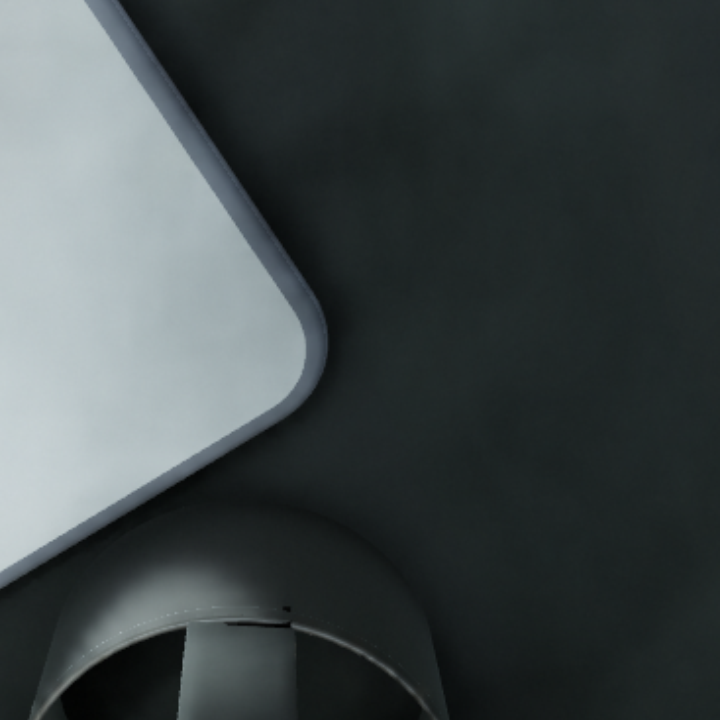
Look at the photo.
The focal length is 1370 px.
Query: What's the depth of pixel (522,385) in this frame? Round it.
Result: 19cm
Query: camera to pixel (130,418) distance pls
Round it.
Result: 18cm
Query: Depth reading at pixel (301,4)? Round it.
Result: 17cm
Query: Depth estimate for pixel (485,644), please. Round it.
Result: 20cm
